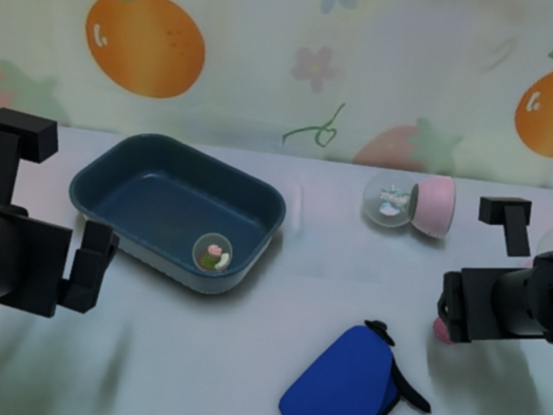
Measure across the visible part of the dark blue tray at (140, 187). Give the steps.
Real span ≈ 16.4 cm
Edges: (143, 261), (204, 153)
Span in pixels = sqrt((204 - 143)^2 + (261 - 153)^2) = 124 px
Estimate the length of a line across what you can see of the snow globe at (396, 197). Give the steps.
Real span ≈ 11.9 cm
Edges: (364, 190), (454, 210)
Span in pixels = sqrt((454 - 364)^2 + (210 - 190)^2) = 92 px
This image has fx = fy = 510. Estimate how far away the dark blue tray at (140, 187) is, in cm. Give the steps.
Distance from the camera = focal length * real span / span in pixels = 510 * 16.4 / 124 = 67.5 cm
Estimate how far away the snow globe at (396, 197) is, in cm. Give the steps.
Distance from the camera = focal length * real span / span in pixels = 510 * 11.9 / 92 = 66.0 cm
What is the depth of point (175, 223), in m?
0.669
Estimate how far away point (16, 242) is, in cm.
35.3
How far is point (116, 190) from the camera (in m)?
0.693
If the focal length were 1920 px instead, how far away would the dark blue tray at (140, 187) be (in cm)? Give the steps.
Distance from the camera = focal length * real span / span in pixels = 1920 * 16.4 / 124 = 253.9 cm
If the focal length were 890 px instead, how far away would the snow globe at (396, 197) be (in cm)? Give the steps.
Distance from the camera = focal length * real span / span in pixels = 890 * 11.9 / 92 = 115.1 cm
